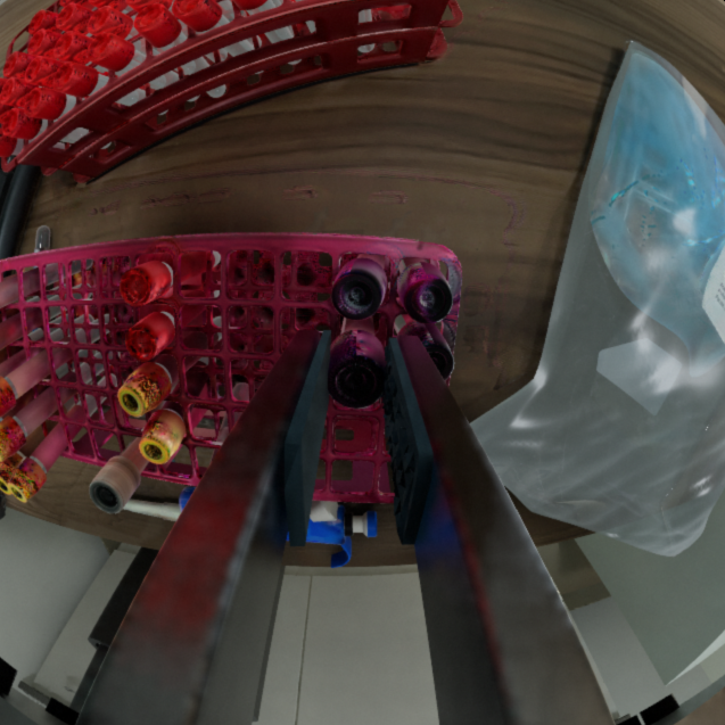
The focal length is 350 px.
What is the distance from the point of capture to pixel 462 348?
19.9 centimetres

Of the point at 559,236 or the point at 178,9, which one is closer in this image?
the point at 178,9

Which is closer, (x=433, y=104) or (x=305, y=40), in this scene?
(x=305, y=40)

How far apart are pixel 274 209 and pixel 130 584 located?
1.143ft

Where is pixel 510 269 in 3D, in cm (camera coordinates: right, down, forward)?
(8.5, -5.3, 18.5)

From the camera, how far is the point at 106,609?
0.204 metres

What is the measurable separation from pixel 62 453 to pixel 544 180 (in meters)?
0.313

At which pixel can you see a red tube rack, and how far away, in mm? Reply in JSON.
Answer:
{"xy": [336, 38], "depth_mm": 113}

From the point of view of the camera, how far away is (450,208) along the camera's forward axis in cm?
17.5

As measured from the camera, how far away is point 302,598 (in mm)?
1034

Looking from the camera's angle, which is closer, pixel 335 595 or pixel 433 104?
pixel 433 104

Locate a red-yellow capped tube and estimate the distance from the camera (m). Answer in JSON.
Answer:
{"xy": [27, 480], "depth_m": 0.104}

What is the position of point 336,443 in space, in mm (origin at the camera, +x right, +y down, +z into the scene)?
(-14, 42, 181)

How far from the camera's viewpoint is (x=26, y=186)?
0.469ft

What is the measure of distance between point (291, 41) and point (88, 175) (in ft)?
0.490

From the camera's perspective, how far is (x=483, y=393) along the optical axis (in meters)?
0.207

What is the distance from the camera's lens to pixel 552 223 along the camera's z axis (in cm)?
17.7

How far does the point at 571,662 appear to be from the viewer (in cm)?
1.6

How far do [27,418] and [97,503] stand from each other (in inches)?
2.75
